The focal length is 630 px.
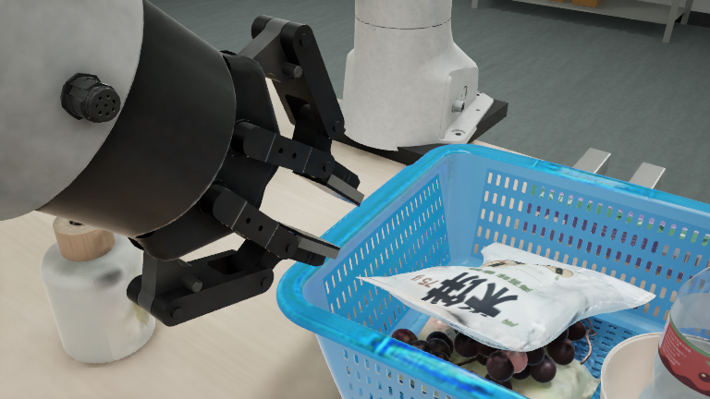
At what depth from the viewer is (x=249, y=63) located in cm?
23.8

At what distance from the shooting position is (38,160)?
15.5 centimetres

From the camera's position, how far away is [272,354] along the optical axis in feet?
1.60

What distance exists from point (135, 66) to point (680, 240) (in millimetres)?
443

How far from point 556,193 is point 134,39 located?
0.42 metres

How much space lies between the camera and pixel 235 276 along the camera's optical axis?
27.0 centimetres

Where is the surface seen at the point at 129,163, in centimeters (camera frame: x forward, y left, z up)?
(18.0, 6.4, 1.0)

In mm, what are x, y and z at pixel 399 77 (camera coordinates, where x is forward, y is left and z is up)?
(713, -50, 138)

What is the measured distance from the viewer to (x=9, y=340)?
49.7 cm

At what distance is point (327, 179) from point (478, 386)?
131 millimetres

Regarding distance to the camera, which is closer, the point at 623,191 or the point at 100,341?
the point at 100,341

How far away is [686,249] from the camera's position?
48.0 cm

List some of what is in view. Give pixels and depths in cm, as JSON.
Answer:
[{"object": "white snack bag", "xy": [477, 301], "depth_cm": 41.2}, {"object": "blue basket", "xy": [373, 353], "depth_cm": 34.2}]

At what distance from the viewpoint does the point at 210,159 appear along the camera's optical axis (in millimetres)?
201

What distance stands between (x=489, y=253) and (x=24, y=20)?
43.8 centimetres

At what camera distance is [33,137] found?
150mm

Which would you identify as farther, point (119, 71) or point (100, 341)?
point (100, 341)

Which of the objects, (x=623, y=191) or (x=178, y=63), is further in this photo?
(x=623, y=191)
